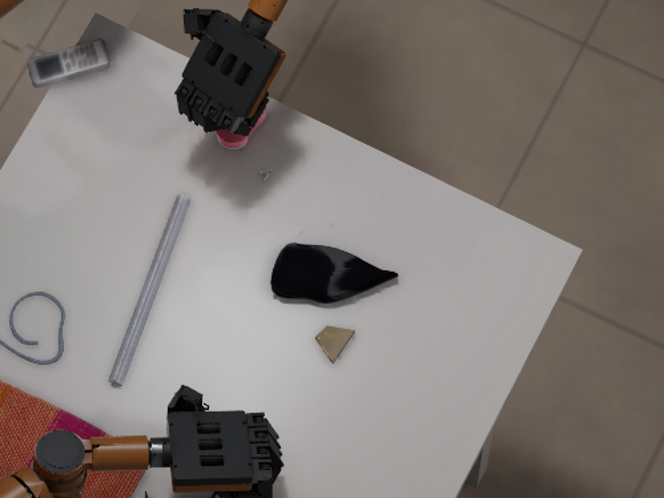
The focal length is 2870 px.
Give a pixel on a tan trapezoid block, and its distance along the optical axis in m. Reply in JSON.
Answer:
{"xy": [334, 345], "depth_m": 4.498}

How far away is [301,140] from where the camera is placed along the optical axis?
15.196 feet

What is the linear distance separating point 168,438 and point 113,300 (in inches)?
13.99

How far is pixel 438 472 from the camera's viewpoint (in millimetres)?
4434

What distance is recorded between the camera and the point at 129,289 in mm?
4542

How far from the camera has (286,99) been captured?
574.9 centimetres

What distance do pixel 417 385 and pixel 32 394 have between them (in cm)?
60.0

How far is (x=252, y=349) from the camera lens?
450.6 centimetres

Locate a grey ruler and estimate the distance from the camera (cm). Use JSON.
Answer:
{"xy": [174, 216], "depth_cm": 456.3}

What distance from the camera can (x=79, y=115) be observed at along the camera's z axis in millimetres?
4649

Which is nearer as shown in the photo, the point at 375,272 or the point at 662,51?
the point at 375,272

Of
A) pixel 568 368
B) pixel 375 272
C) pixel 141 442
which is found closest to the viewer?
pixel 141 442

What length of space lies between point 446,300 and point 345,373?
0.659 feet

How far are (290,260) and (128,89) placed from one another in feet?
1.342

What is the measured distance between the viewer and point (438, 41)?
5.793 meters

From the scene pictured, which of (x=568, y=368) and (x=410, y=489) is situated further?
(x=568, y=368)

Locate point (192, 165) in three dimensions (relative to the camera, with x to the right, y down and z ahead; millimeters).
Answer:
(-225, -134, 4617)

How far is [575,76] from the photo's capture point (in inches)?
226.95

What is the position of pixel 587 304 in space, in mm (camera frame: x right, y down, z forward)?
(498, 108, 5592)
